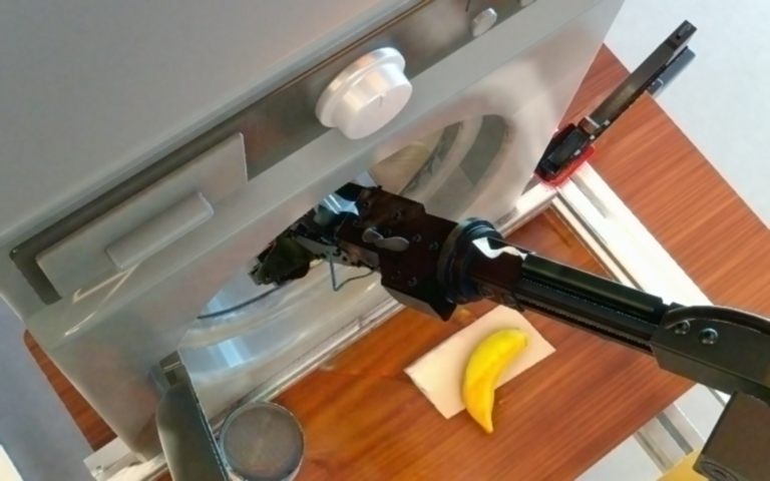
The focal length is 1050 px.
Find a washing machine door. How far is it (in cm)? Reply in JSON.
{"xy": [186, 458], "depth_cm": 54.1}
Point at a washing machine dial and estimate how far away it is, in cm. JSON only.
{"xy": [369, 106], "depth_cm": 48.5}
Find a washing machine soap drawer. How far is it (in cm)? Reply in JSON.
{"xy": [170, 209], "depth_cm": 47.0}
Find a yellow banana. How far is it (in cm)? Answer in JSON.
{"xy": [488, 352], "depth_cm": 87.6}
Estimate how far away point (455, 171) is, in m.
0.79
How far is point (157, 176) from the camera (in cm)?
45.0
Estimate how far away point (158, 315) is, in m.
0.55
